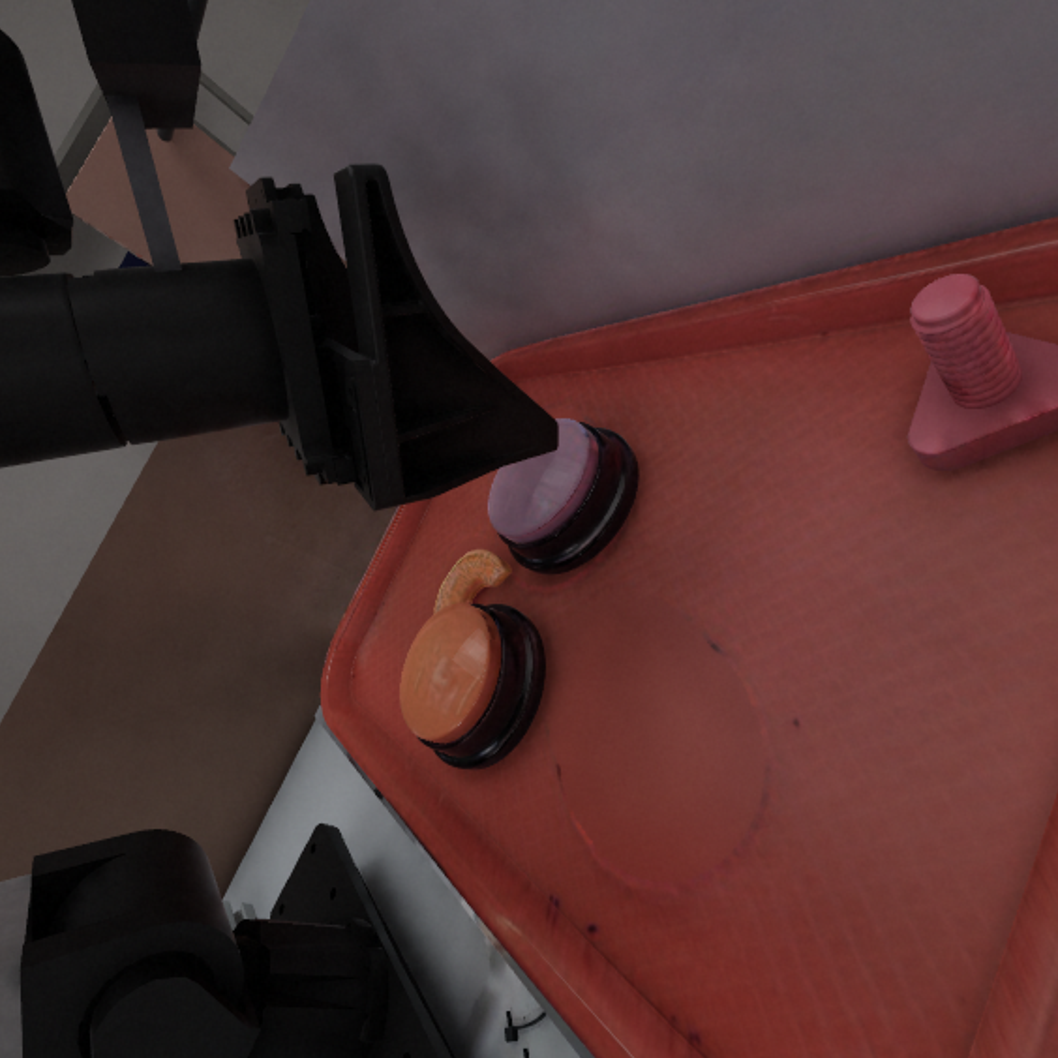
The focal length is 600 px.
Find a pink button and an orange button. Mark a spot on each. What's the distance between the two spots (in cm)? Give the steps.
Pink button: at (576, 498), depth ≈ 28.8 cm
Orange button: at (454, 663), depth ≈ 28.8 cm
Difference across the image ≈ 9.9 cm
Depth difference = 28.8 − 28.8 = 0.0 cm
Straight-line distance = √(difference across the image² + depth difference²) = √(9.9² + 0.0²) = 9.9 cm
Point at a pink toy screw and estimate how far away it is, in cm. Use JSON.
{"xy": [993, 370], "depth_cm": 17.5}
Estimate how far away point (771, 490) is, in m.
0.244
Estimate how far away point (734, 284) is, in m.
0.284
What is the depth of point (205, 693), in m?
0.480
